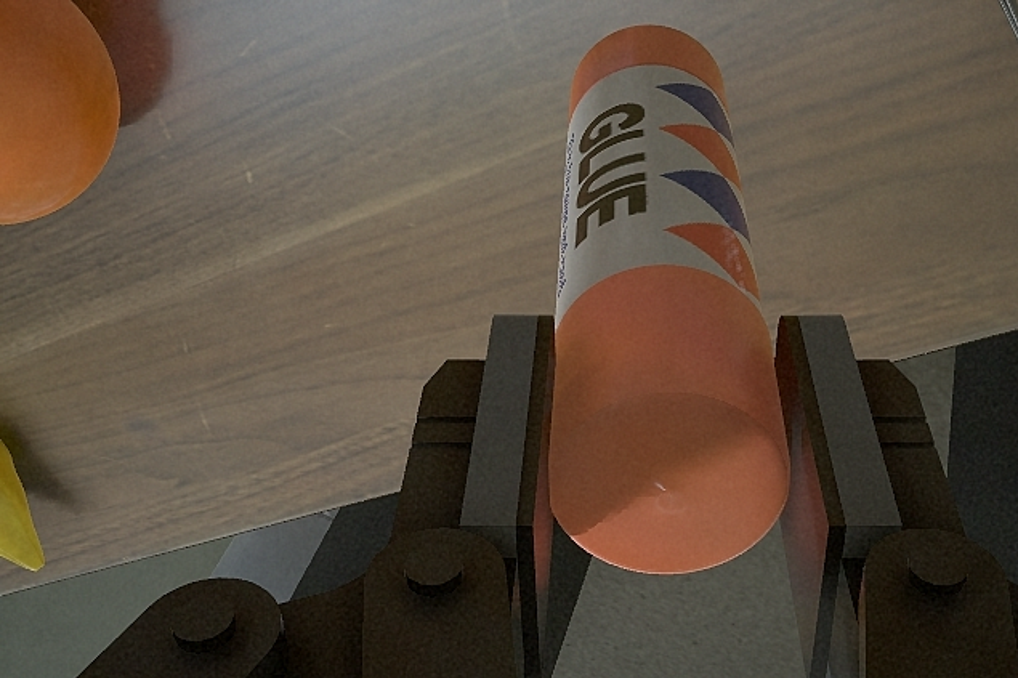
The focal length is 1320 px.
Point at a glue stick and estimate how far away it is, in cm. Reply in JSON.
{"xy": [650, 77], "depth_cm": 20.1}
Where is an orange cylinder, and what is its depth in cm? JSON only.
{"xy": [685, 451], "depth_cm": 13.9}
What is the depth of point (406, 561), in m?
0.111
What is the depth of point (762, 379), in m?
0.145
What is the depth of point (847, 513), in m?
0.120
